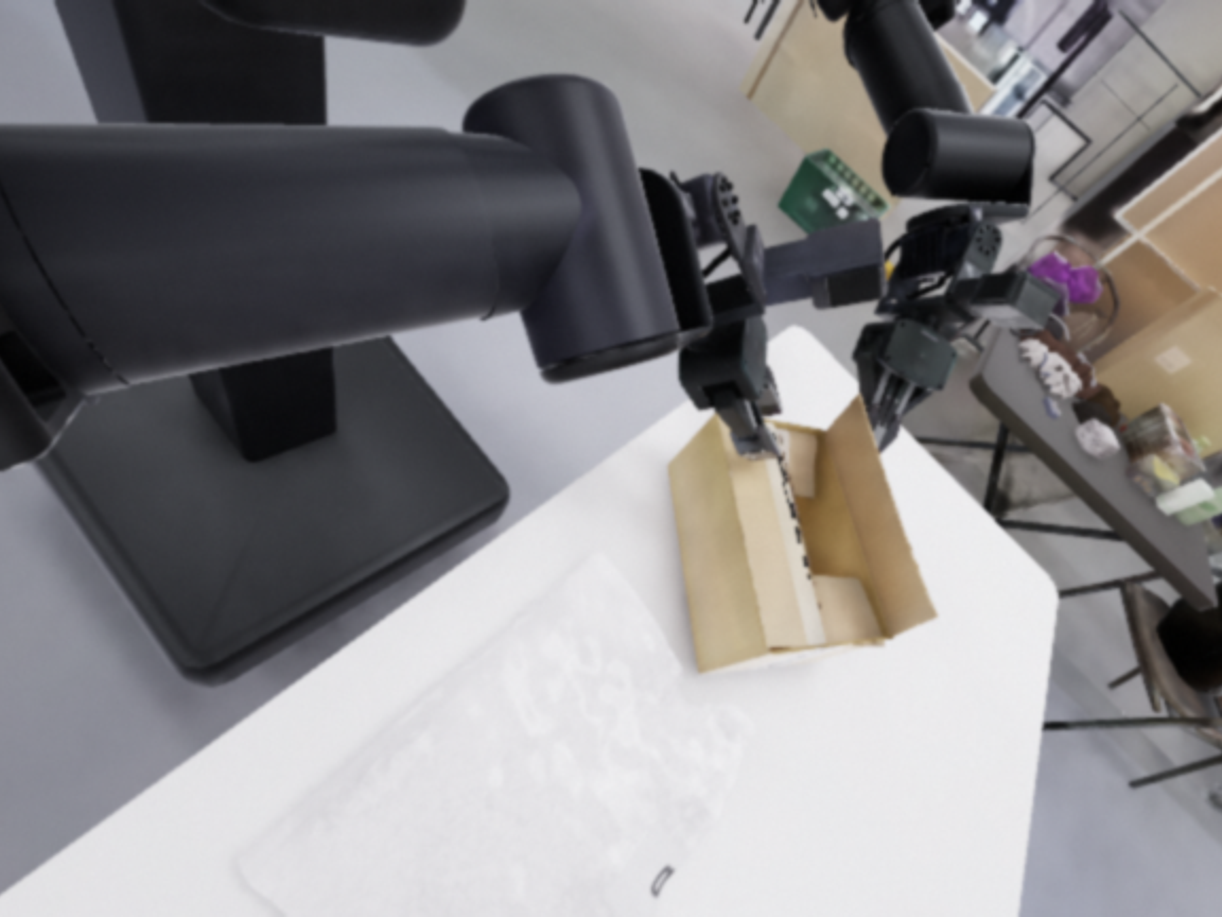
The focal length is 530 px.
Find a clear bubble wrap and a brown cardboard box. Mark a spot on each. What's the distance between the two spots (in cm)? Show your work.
Clear bubble wrap: at (569, 814), depth ≈ 36.2 cm
Brown cardboard box: at (794, 546), depth ≈ 46.4 cm
Offset across the image ≈ 24.1 cm
Depth offset = 46.4 - 36.2 = 10.2 cm
Total distance = sqrt(offset across the image^2 + depth offset^2) = sqrt(24.1^2 + 10.2^2) = 26.2 cm
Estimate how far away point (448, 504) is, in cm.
102.6
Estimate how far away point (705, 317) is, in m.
0.303
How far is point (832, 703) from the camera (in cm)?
52.6
